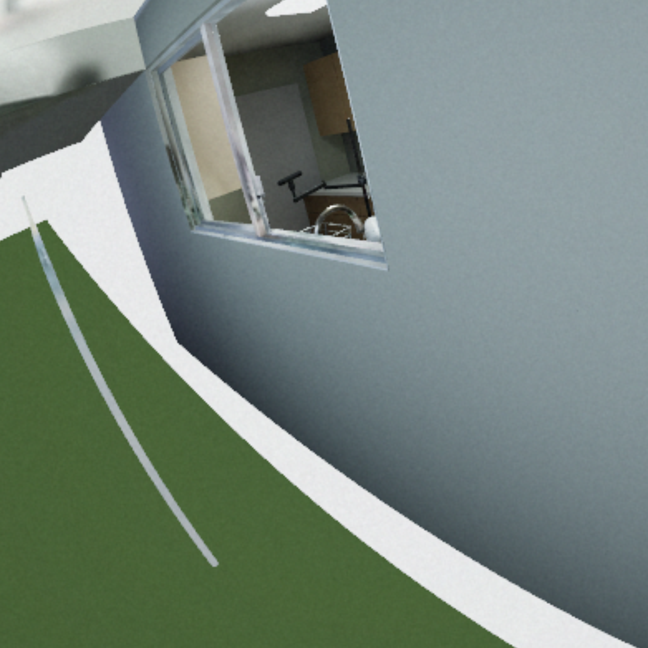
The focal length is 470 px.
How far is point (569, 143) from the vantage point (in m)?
0.676

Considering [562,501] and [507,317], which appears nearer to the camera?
[507,317]

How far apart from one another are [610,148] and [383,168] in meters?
0.571

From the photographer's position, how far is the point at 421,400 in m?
1.419

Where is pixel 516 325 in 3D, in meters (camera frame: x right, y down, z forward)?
(0.423, 0.008, 0.973)

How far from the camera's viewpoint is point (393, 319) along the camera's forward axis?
4.400 feet

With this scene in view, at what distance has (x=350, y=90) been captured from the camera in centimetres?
103.8

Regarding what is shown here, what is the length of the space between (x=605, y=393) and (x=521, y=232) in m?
0.384

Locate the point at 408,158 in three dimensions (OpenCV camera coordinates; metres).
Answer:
(0.189, -0.375, 1.001)

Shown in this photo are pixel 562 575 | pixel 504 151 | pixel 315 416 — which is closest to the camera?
pixel 504 151

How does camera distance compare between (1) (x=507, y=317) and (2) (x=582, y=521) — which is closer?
(1) (x=507, y=317)

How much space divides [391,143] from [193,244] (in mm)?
1799

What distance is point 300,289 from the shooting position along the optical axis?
172.8 cm

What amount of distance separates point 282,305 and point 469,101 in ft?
4.162

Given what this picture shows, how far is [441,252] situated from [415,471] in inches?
37.53

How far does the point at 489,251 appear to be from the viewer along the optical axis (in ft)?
3.084

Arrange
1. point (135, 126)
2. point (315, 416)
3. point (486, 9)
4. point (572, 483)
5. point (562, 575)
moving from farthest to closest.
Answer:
point (135, 126) > point (315, 416) > point (562, 575) > point (572, 483) > point (486, 9)

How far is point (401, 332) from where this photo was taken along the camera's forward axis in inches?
52.69

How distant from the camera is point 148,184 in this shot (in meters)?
2.866

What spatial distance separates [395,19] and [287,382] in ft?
5.836

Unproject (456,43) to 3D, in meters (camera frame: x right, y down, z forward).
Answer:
(0.245, -0.529, 0.749)

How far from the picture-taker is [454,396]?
127.4 centimetres

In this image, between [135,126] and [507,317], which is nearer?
[507,317]
